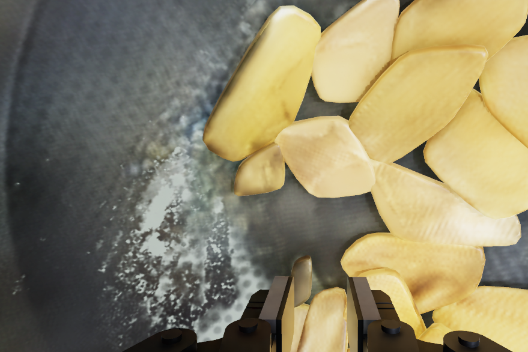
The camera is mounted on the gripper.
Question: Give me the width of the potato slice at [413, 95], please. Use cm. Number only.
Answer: 3.2

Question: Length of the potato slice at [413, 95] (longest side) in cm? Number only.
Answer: 5.7

